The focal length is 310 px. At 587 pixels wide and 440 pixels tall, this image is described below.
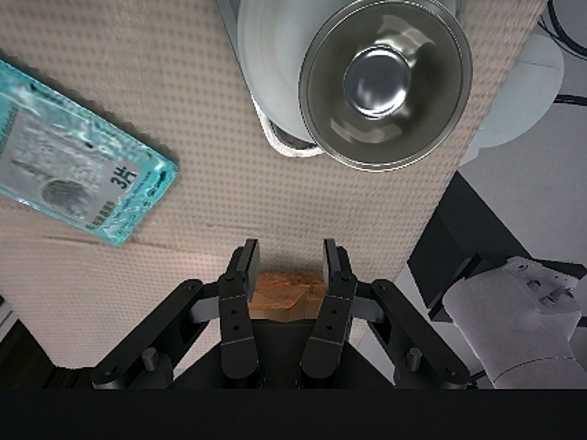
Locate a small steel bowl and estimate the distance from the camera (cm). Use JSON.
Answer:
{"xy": [407, 92], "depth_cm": 28.9}

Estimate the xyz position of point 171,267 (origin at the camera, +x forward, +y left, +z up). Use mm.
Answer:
(464, 182, -71)

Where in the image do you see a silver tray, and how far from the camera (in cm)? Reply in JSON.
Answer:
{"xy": [278, 135], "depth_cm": 31.6}

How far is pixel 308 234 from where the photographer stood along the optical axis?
1.414 feet

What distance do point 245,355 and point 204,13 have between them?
10.97 inches

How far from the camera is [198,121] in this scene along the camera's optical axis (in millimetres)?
323

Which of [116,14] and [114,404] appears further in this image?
[116,14]

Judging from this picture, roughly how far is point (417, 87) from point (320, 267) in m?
0.287

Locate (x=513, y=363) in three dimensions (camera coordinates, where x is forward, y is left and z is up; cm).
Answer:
(39.7, -29.4, -19.2)

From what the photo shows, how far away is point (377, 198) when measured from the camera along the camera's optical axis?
39.5 cm

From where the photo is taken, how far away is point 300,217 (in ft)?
1.349

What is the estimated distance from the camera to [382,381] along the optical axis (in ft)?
0.345

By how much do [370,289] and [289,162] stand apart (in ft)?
0.760

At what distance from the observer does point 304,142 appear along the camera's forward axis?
1.071 ft

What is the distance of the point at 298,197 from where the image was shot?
389 millimetres

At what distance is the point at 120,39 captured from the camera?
0.274m

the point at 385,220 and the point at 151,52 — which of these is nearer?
the point at 151,52

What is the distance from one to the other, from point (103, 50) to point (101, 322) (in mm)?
458

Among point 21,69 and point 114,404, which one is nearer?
point 114,404
